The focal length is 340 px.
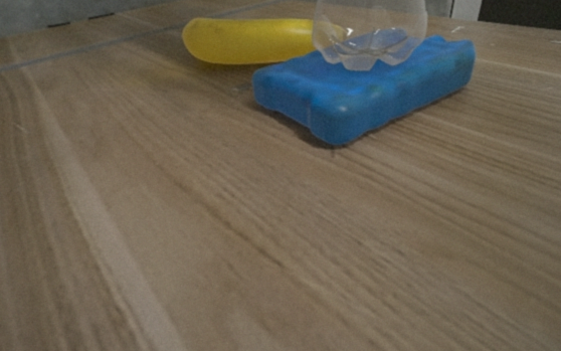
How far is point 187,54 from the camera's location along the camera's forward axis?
360mm

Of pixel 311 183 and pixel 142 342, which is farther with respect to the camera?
pixel 311 183

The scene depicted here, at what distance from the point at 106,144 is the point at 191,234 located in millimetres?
111

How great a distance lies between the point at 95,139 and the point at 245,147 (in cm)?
10.3

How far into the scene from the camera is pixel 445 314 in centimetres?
10.2

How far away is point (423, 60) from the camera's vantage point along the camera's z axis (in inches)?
8.24

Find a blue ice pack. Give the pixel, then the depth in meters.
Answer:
(337, 93), 0.185 meters

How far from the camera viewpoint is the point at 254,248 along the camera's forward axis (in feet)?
0.431

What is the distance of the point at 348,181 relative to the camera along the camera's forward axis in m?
0.160

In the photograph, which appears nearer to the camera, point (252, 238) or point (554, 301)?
point (554, 301)

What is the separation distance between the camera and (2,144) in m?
0.229

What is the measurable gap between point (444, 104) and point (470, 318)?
150 mm

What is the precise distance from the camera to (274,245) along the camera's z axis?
132 mm

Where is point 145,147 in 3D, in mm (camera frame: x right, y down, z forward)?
(-81, -17, 206)

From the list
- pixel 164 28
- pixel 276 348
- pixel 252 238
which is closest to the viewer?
pixel 276 348

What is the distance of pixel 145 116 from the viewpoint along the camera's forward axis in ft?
0.798

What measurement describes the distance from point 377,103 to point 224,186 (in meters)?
0.091

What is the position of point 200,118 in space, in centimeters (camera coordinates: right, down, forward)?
(-5.4, -3.8, 23.2)
